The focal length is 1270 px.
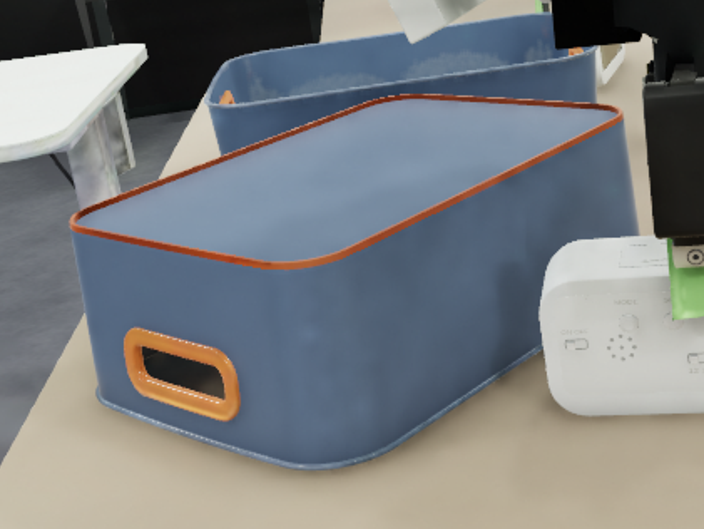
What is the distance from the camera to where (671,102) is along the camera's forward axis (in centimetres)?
45.0

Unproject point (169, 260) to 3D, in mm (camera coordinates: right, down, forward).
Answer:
(-82, -2, 578)

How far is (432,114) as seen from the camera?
0.749 meters

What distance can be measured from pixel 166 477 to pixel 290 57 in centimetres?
52.9

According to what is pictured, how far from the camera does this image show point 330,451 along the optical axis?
1.808 ft

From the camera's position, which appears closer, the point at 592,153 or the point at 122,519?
the point at 122,519

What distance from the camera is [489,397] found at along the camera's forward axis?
594 mm

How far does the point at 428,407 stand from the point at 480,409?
0.026m

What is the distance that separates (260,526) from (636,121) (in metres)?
0.606

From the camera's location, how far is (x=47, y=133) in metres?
1.403

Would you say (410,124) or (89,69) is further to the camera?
(89,69)

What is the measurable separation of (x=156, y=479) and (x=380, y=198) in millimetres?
165

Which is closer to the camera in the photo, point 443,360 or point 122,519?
point 122,519

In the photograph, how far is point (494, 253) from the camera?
0.600 m

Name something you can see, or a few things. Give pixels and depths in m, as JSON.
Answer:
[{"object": "white digital clock", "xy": [592, 365], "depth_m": 0.549}, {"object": "blue basket", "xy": [308, 283], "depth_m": 0.529}]

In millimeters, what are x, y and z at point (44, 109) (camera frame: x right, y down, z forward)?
(-367, -185, 1536)

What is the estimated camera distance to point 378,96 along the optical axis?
0.844 meters

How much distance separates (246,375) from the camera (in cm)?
56.3
